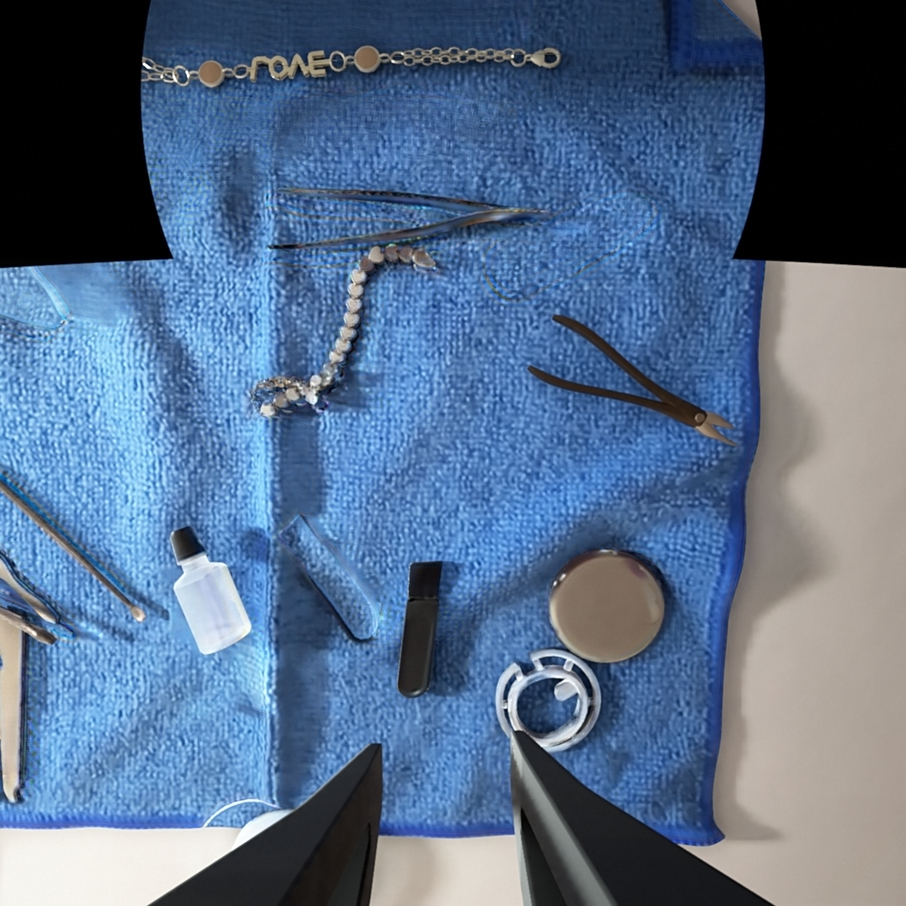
Question: From the camera's perspective on the wrist, up or down to point at the metal tweezers?
Answer: up

Question: How far is the silver charm bracelet chain from my fingertips?
Answer: about 21.7 cm

Question: Estimate the left/right move needed to align the gripper with the small brown pliers.
Answer: 8.0 cm to the right

Question: how far the surface at 641,8 from gripper fingers
Answer: about 23.4 cm

Question: Question for the scene: gripper goes 9 cm ahead in its facing direction — is the small black brush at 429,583 still beyond it?
Answer: no

Question: How much up or down, in end-effector terms, separates the jaws' aim from the small black brush?
Answer: 2.0 cm up

